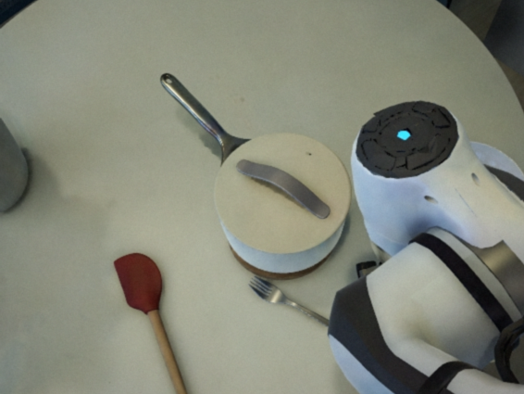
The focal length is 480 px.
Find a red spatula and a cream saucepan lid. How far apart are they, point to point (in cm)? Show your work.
Red spatula: at (131, 271), depth ≈ 76.8 cm
Cream saucepan lid: at (312, 198), depth ≈ 68.5 cm
Difference across the image ≈ 30.7 cm
Depth difference = 76.8 − 68.5 = 8.3 cm
Straight-line distance = √(difference across the image² + depth difference²) = √(30.7² + 8.3²) = 31.8 cm
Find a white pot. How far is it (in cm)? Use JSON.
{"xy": [287, 265], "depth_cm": 70.9}
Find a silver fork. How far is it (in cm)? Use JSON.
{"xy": [275, 295], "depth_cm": 76.1}
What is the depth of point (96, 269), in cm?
78.2
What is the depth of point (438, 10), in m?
1.05
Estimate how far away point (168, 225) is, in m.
0.82
